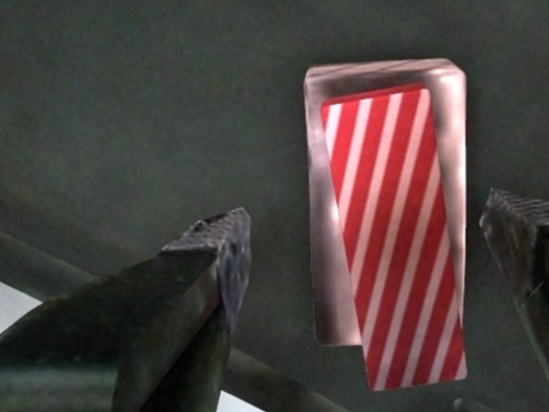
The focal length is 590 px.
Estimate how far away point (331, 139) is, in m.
0.129
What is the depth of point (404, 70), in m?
0.134
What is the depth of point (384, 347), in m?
0.144
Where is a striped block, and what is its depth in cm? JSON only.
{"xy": [417, 150], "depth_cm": 12.9}
